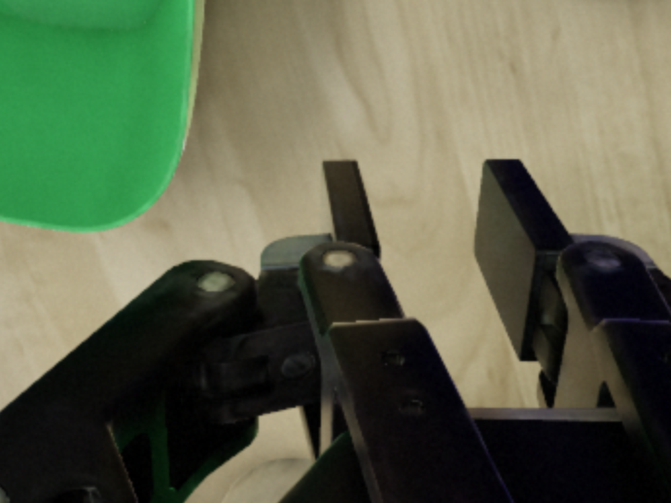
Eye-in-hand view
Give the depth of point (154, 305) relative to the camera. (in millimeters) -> approximately 115 millimetres
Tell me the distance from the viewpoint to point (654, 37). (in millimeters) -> approximately 278 millimetres
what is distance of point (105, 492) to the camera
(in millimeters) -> approximately 85 millimetres
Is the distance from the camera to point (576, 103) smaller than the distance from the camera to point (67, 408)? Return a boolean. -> false
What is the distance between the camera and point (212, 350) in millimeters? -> approximately 119 millimetres
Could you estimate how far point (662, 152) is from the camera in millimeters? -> approximately 294 millimetres
